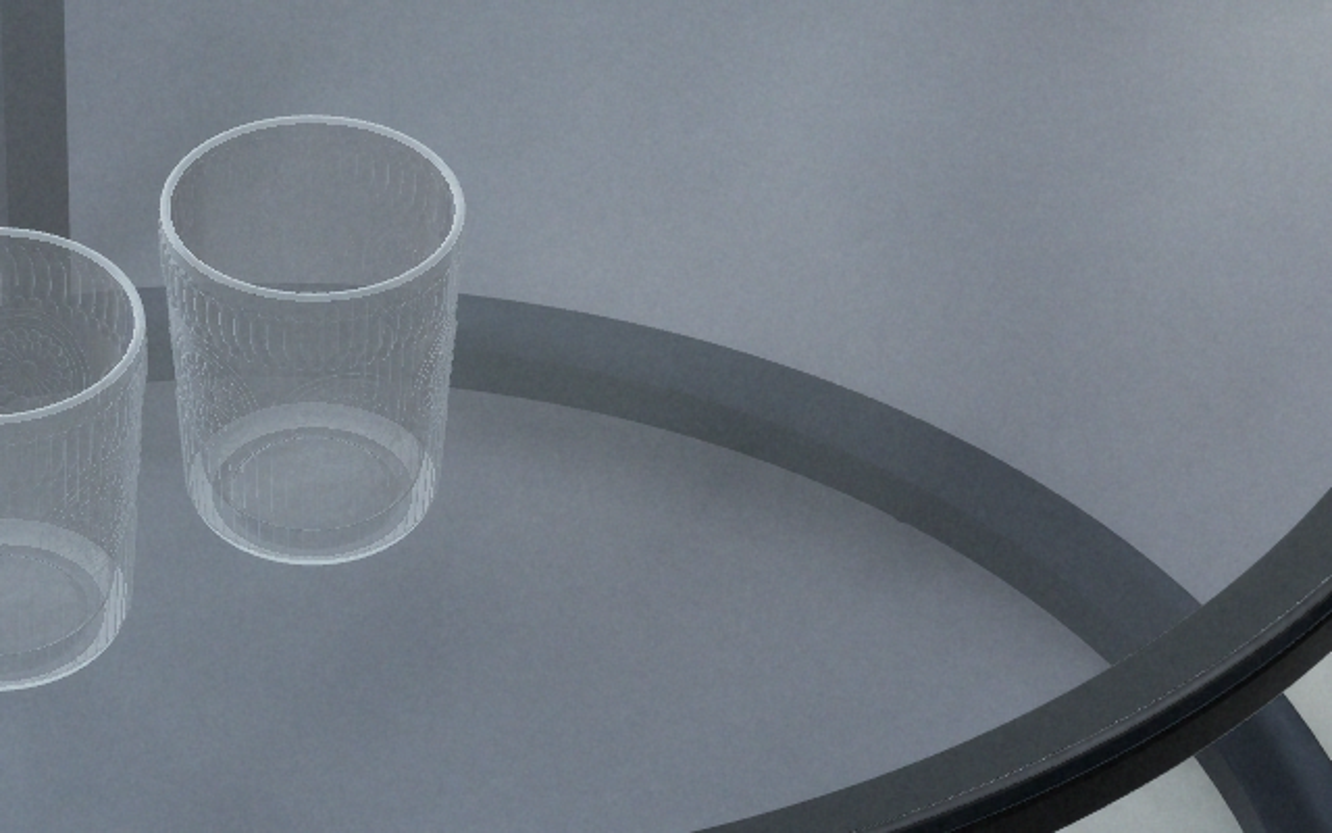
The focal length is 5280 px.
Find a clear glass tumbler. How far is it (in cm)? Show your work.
Location: (331, 421)
Opposite edges: (312, 116), (312, 564)
Size in the image = 564 − 116 = 448 px
Physical size ≈ 11.8 cm
Distance from the camera = focal length × physical size ÷ size in the image = 5280 × 11.8 ÷ 448 = 139.1 cm
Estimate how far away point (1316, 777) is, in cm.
195.4
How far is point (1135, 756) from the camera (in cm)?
137.2
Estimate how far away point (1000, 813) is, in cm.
135.1
